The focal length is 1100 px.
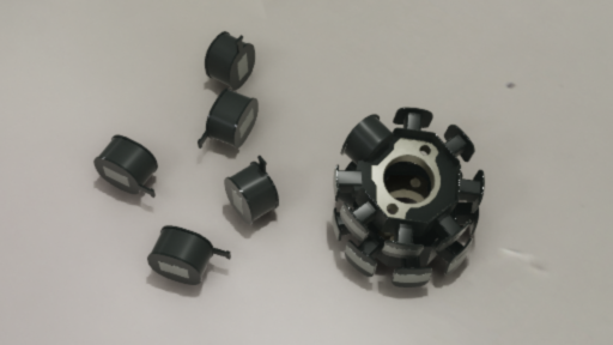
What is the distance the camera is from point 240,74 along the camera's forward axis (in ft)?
2.335

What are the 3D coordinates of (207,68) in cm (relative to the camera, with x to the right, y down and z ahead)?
(-6.4, -6.7, 71.1)

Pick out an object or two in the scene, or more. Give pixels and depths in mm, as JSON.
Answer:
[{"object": "loose coil", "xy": [252, 193], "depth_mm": 639}]

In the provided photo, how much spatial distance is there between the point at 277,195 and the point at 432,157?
9.4 centimetres

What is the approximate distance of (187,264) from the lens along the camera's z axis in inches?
24.32

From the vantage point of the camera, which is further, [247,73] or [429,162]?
[247,73]

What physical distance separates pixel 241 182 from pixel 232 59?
0.095 metres

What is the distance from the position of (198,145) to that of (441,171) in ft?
0.506

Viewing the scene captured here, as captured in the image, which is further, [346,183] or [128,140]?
[128,140]

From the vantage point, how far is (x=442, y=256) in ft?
2.096

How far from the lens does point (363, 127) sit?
0.622 metres

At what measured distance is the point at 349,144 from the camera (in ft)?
2.057

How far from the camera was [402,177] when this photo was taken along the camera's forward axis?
0.657 meters

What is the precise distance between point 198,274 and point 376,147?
4.90 inches

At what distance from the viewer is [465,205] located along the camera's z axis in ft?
2.121

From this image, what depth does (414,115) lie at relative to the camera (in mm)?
639

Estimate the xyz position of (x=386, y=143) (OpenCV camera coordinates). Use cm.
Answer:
(4.6, -1.7, 63.1)
